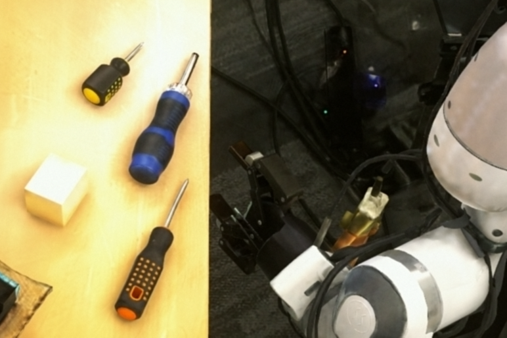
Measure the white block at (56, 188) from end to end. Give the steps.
True span ≈ 6.8 cm
Edge pixels: (38, 216), (74, 163)
Apparent span = √((74 − 38)² + (216 − 163)²) = 64 px
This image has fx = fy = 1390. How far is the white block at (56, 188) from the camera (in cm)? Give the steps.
Depth = focal length × true span / apparent span = 1390 × 6.8 / 64 = 147.7 cm
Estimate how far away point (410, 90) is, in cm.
268.8
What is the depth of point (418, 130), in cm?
189.8
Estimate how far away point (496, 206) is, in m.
1.251
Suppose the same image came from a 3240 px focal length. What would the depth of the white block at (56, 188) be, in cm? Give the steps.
Depth = focal length × true span / apparent span = 3240 × 6.8 / 64 = 344.2 cm
